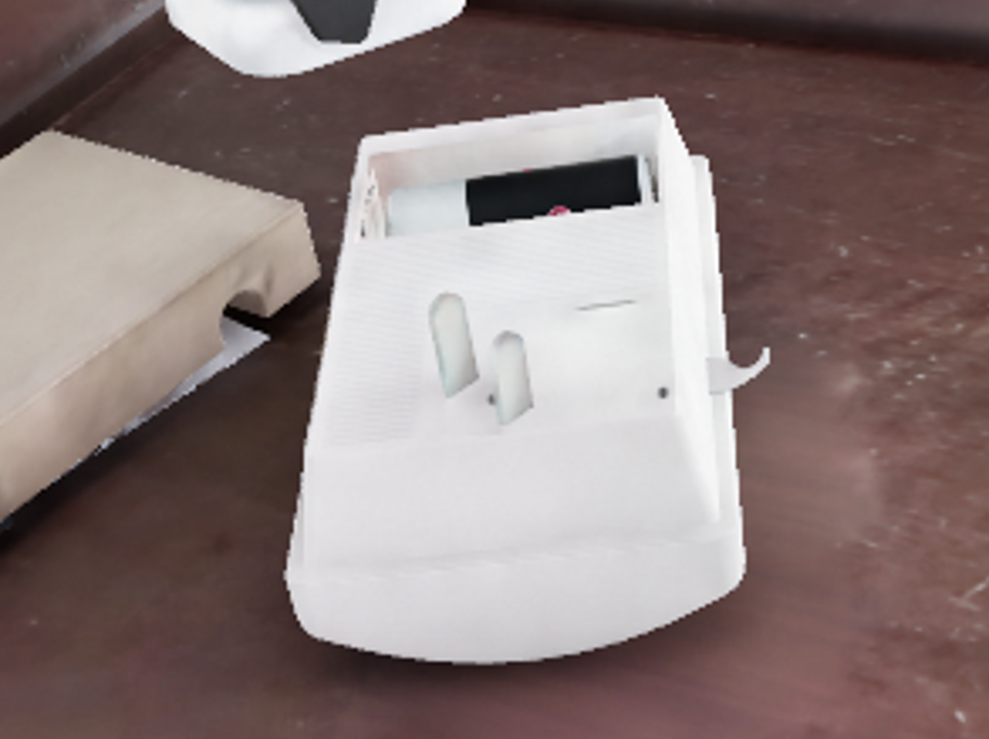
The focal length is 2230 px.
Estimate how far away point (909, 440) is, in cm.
39.0
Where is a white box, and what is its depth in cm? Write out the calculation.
Position in the image: (585, 423)
Edge pixels: (321, 353), (728, 401)
Size in the image = √((728 - 321)² + (401 - 353)²) = 410 px
True size ≈ 6.8 cm
Depth = focal length · true size / size in the image = 2230 · 6.8 / 410 = 37.0 cm
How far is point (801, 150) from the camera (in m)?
0.48
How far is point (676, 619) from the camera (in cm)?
35.2
